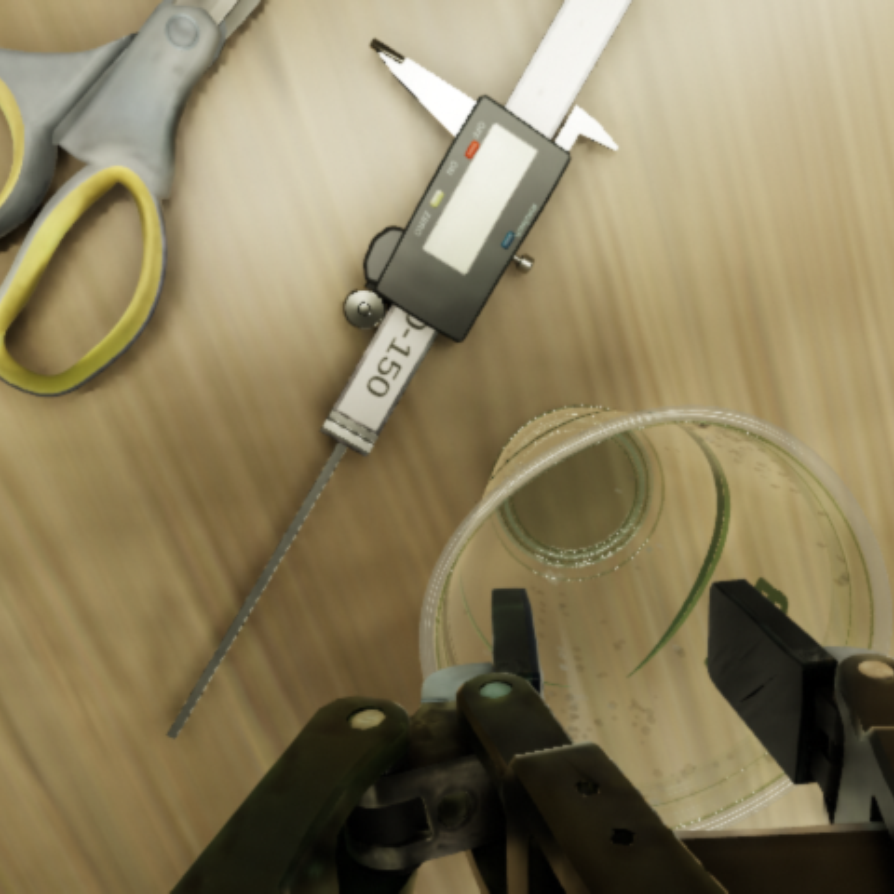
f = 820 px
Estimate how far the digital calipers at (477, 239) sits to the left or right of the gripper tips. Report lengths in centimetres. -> left by 2.4
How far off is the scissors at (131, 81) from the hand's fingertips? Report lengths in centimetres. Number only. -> 18.5
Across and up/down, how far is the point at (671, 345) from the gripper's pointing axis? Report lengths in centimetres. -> right by 3.6, then up by 4.6
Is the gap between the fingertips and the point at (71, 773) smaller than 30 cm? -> Yes.
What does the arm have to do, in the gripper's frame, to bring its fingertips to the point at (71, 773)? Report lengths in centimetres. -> left by 16.0, then down by 9.6, then forward by 9.7
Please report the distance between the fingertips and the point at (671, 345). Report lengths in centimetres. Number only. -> 11.2
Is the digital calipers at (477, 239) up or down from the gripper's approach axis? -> up
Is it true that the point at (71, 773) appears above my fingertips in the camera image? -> No.
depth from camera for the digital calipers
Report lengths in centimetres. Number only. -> 22.8
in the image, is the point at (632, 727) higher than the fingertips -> No.
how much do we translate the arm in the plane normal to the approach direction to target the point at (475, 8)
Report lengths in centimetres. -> left by 2.4, then up by 14.0
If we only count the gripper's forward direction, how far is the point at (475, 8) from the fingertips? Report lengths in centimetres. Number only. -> 9.6
